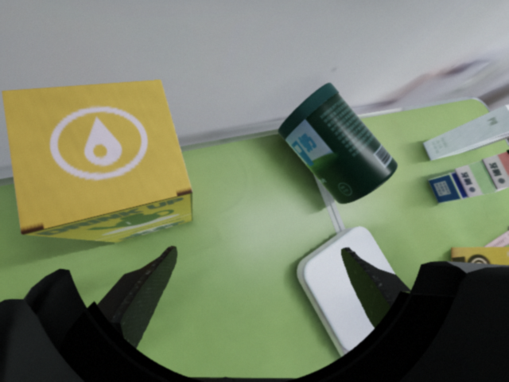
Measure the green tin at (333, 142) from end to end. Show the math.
Actual size ≈ 13.4 cm
Edges: (310, 114), (373, 190)
Size in pixels = sqrt((373 - 310)^2 + (190 - 114)^2) = 99 px
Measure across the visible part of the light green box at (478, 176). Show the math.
Actual size ≈ 5.9 cm
Edges: (474, 162), (485, 194)
Size in pixels = sqrt((485 - 474)^2 + (194 - 162)^2) = 34 px
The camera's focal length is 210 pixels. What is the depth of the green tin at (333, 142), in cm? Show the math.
Depth = focal length * actual size / size in pixels = 210 * 13.4 / 99 = 28.4 cm
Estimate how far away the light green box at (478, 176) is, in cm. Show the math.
Depth = focal length * actual size / size in pixels = 210 * 5.9 / 34 = 36.4 cm
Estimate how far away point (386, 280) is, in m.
0.097
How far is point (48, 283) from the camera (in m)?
0.013
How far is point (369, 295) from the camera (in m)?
0.097
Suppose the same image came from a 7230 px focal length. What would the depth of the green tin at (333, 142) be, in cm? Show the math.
Depth = focal length * actual size / size in pixels = 7230 * 13.4 / 99 = 978.6 cm
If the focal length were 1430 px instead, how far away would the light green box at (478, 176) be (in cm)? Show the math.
Depth = focal length * actual size / size in pixels = 1430 * 5.9 / 34 = 248.1 cm
